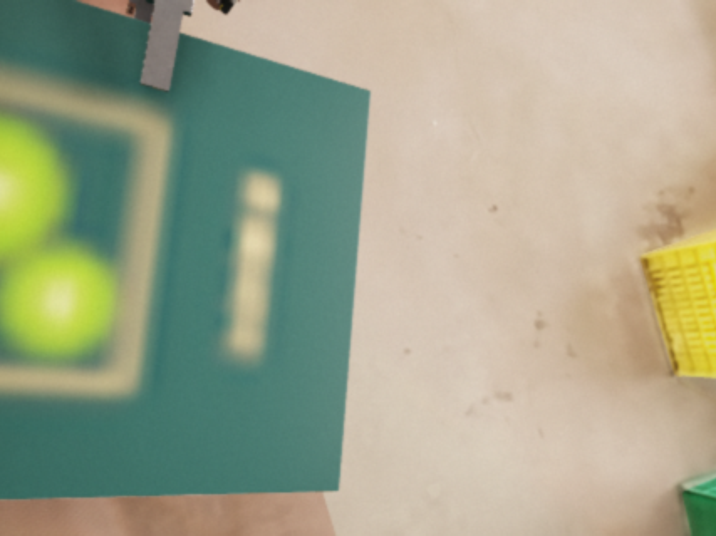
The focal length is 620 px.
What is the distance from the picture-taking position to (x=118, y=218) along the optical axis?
378 mm

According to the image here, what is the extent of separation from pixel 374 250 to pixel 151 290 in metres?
1.068

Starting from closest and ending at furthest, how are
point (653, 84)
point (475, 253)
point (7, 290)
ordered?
point (7, 290) < point (475, 253) < point (653, 84)

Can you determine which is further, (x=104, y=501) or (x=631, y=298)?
(x=631, y=298)

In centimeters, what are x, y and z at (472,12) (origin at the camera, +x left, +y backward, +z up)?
(-29.6, -161.2, 66.3)

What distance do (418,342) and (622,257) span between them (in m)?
0.668

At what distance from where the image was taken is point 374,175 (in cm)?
145.9

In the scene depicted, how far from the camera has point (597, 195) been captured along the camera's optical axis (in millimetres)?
1694

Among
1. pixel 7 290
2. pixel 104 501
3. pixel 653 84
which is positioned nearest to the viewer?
pixel 7 290

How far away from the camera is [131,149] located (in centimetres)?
38.6

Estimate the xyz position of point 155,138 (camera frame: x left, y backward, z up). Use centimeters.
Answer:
(12.9, -39.3, 8.2)

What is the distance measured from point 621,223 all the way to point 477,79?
1.858ft

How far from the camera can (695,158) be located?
6.051ft

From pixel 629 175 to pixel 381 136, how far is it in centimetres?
75.5

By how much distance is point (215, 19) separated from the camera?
1.363m

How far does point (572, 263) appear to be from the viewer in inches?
64.51

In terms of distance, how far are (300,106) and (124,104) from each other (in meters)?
0.120

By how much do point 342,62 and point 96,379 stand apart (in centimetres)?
123.3

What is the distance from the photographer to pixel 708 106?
1890 millimetres

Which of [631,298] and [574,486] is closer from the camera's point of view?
[574,486]

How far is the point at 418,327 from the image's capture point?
145.5 cm

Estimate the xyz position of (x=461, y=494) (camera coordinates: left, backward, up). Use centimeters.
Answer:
(-24.2, -144.8, -52.9)
